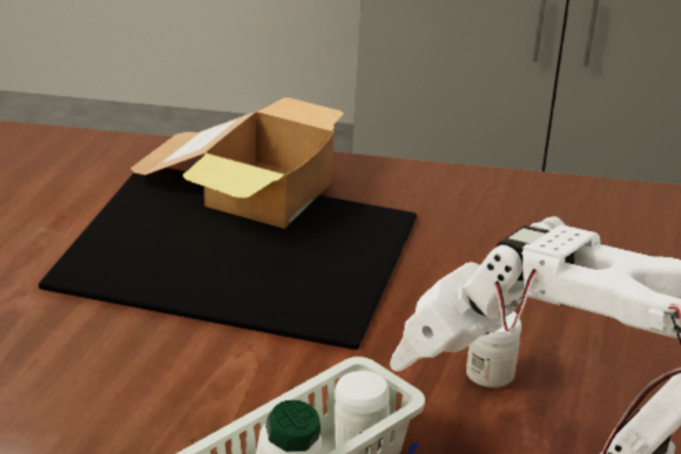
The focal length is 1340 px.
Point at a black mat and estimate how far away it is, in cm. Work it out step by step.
Pixel: (226, 281)
Edges: (88, 224), (388, 281)
Size in the image = sqrt((388 - 88)^2 + (281 - 224)^2) = 305 px
True size ≈ 29.6 cm
Depth = focal length * true size / size in the image = 1340 * 29.6 / 305 = 130.0 cm
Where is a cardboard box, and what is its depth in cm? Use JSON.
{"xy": [274, 149], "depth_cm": 139.6}
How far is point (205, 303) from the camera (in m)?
1.19
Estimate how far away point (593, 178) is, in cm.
146.5
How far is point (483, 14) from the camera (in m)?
2.59
